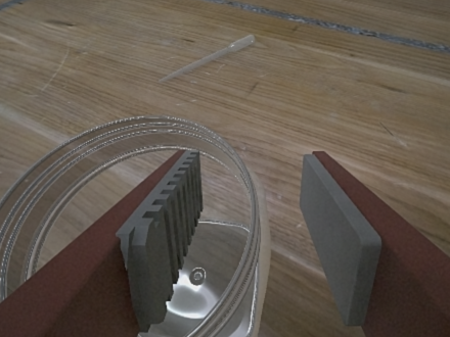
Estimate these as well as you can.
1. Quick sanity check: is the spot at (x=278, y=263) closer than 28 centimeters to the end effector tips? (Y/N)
Y
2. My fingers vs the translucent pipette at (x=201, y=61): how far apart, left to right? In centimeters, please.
That's 6.5 centimeters to the left.
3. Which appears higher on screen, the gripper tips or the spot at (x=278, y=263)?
The gripper tips are higher in the photo.
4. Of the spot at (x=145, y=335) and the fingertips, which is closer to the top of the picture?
The fingertips are closer to the top edge than the spot at (x=145, y=335).
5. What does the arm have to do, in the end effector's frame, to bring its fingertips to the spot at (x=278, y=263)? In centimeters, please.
The TCP reaches the spot at (x=278, y=263) after a tool-frame translation of 2.2 centimeters to the right, 10.5 centimeters down and 7.7 centimeters forward.
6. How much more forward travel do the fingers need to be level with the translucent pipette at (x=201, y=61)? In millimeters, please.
Still 276 millimeters.
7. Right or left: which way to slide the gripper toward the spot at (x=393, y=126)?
right
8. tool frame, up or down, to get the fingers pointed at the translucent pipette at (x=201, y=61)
In the gripper frame, pointing straight at the translucent pipette at (x=201, y=61) requires the gripper to move up.
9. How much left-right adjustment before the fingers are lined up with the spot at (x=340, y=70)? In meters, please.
For the spot at (x=340, y=70): 0.119 meters to the right.
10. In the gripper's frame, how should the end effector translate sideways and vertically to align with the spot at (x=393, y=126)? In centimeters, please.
To line the gripper up with the spot at (x=393, y=126) in its own frame, it should move 15.7 centimeters to the right and 2.1 centimeters down.
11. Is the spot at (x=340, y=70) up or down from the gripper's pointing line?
In the tool frame, pointing straight at the spot at (x=340, y=70) requires the gripper to move up.
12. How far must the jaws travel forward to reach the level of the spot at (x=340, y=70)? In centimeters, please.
Still 27.0 centimeters.
